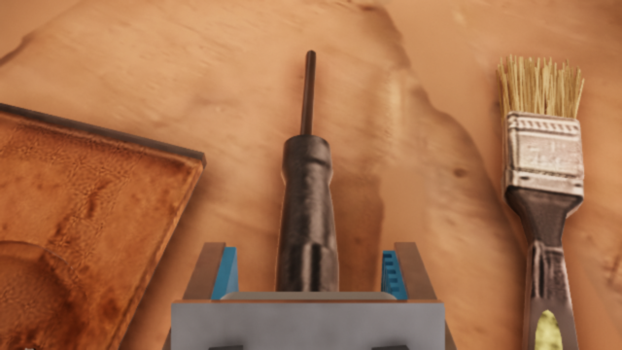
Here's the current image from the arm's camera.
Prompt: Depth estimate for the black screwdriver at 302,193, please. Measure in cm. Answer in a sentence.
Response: Looking through the camera, the black screwdriver at 302,193 is about 19.3cm away.

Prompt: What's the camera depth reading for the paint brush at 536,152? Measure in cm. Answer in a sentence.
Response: In camera coordinates, the paint brush at 536,152 has a depth of 21.3cm.

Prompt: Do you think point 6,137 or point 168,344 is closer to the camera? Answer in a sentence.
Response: Point 6,137 and point 168,344 differ in depth, and the closer of them is point 168,344.

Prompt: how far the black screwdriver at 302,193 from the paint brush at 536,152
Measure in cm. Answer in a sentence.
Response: Between the black screwdriver at 302,193 and the paint brush at 536,152, the distance is 8.6cm.

